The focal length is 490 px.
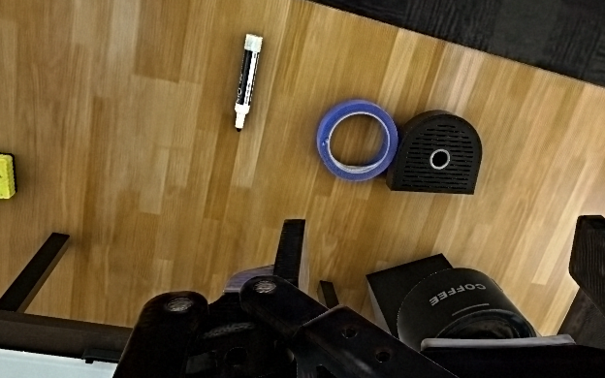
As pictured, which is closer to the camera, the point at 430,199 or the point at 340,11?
the point at 340,11

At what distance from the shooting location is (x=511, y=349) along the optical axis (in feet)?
0.307

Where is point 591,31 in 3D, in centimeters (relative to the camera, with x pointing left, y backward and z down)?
(-85.0, -137.8, -46.3)

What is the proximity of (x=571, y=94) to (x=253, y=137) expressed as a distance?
1.450ft

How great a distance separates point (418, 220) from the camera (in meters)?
0.702

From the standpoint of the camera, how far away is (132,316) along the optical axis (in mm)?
707

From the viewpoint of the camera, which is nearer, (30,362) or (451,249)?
(30,362)

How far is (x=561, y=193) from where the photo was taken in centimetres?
71.2

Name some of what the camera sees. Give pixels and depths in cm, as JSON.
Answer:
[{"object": "marker", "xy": [245, 101], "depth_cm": 59.8}, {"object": "blue tape roll", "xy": [322, 145], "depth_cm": 62.0}, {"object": "drip tray", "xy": [400, 171], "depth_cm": 63.7}, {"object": "black stand", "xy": [30, 330], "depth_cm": 47.5}]

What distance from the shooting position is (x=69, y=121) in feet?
1.979

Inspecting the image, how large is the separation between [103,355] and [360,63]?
43.0 cm

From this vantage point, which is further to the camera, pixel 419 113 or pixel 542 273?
pixel 542 273

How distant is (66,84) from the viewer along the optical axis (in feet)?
1.929

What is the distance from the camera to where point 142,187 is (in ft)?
2.103

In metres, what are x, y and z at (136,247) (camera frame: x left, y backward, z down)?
(0.218, -0.670, 0.078)

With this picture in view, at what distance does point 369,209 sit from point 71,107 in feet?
1.295

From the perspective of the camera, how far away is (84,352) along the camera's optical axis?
19.00 inches

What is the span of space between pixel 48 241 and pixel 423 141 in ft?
1.579
